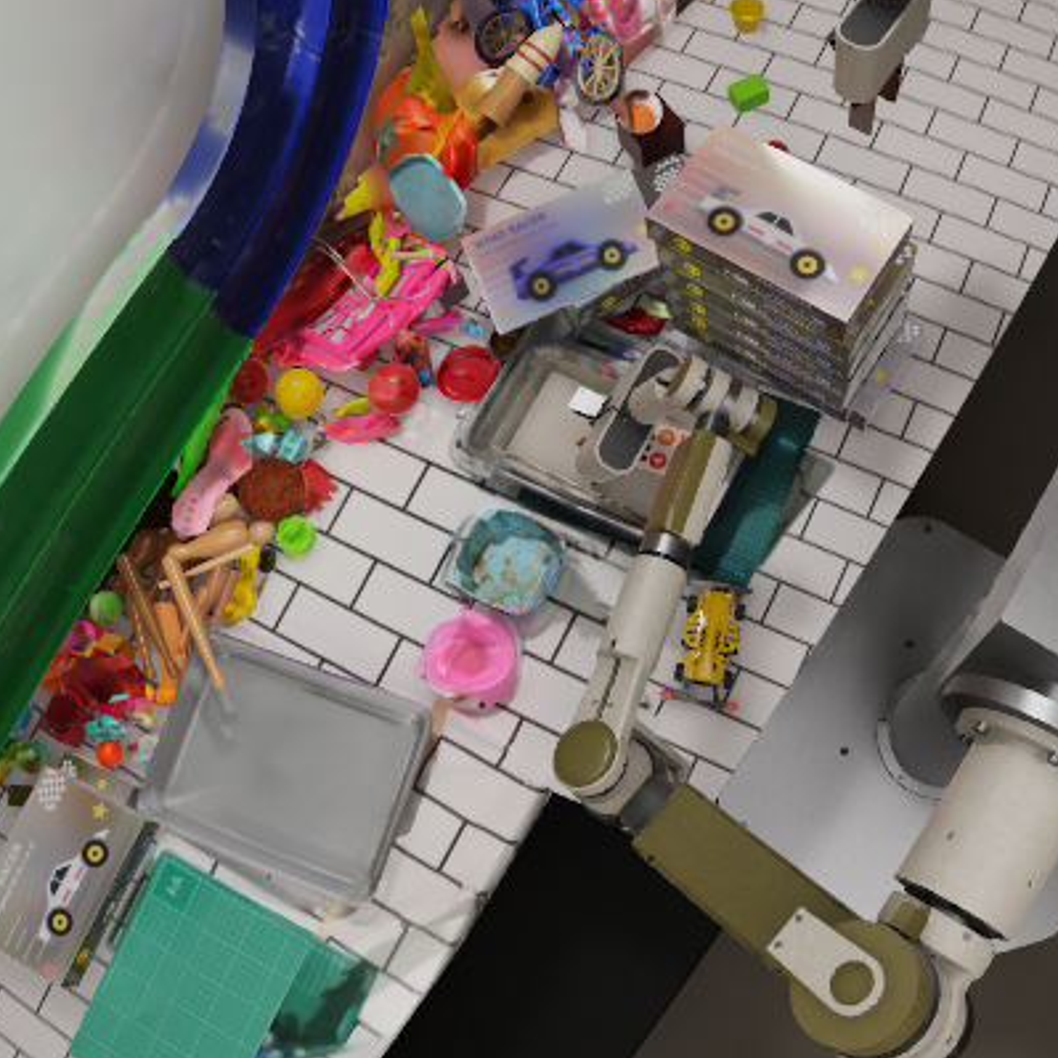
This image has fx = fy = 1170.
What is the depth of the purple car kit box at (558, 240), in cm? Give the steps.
Actual size ≈ 12.6 cm
Edges: (543, 204), (584, 299)
Size in pixels = √((584 − 543)² + (299 − 204)²) = 103 px
Distance from the camera = focal length × actual size / size in pixels = 1170 × 12.6 / 103 = 143.1 cm
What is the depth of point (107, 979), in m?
1.229
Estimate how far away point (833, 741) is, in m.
1.642
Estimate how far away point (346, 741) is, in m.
1.329
